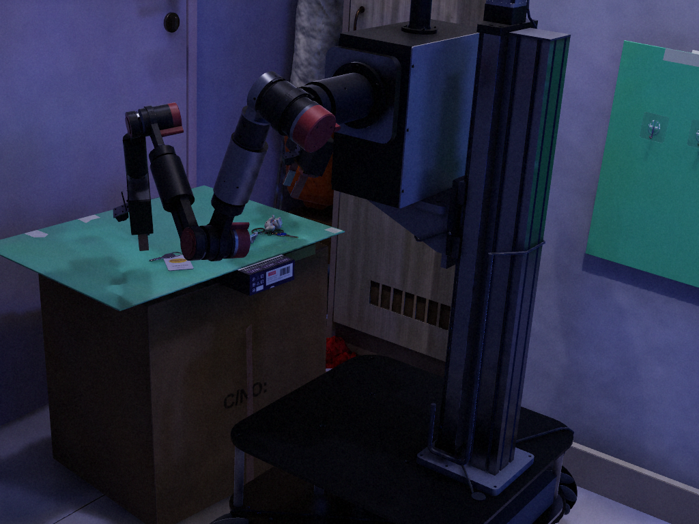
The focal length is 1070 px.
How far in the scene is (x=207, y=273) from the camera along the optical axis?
89.29 inches

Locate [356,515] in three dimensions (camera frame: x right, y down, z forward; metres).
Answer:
(0.015, 0.546, 2.309)

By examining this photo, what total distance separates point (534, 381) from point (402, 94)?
1.09 m

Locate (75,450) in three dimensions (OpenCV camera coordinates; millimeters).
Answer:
(-662, 456, 2593)

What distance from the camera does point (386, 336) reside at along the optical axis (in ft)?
10.50

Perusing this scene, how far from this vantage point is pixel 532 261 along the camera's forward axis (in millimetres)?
2012

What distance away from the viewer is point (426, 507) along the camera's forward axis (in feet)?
6.73

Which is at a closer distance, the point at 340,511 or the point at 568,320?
the point at 340,511

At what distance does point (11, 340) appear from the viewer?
2.77 meters

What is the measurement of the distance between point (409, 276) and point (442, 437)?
3.223 ft

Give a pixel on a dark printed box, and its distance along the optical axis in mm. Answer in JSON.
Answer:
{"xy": [255, 277], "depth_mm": 2296}

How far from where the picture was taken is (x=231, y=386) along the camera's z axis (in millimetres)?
2481

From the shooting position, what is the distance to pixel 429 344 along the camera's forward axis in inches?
122.55

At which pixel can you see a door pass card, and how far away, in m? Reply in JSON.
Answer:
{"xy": [179, 260], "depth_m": 2.325}

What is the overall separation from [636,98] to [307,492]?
1.13m

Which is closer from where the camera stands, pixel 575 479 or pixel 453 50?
pixel 453 50

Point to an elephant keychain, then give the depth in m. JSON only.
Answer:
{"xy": [276, 224], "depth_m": 2.527}

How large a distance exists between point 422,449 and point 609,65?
0.94 meters

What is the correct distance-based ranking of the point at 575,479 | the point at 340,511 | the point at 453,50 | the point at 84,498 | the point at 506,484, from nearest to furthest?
the point at 453,50 < the point at 506,484 < the point at 340,511 < the point at 84,498 < the point at 575,479

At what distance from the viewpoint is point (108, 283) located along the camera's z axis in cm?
220.2
